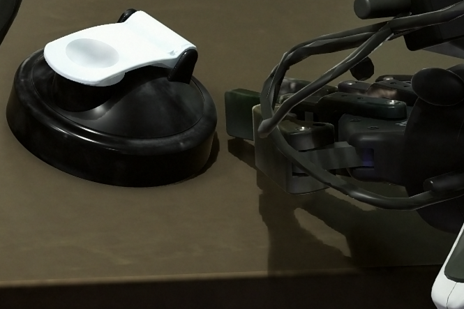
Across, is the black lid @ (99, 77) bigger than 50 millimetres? Yes
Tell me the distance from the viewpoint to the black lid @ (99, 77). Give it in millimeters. The black lid @ (99, 77) sits about 1157 millimetres away.
